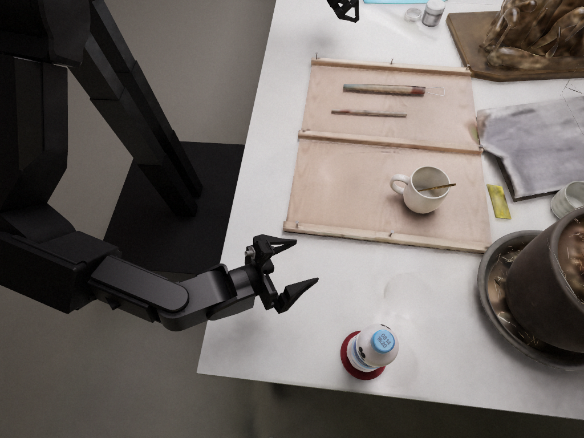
Of the two, the small jar at [432, 19] and the flat yellow block at [498, 197], the one nearest the camera is the flat yellow block.
Measured from the camera, the plastic bottle at [357, 352] is 0.526 m away.
The photo places the spot at pixel [109, 55] at a depth of 0.820 m.
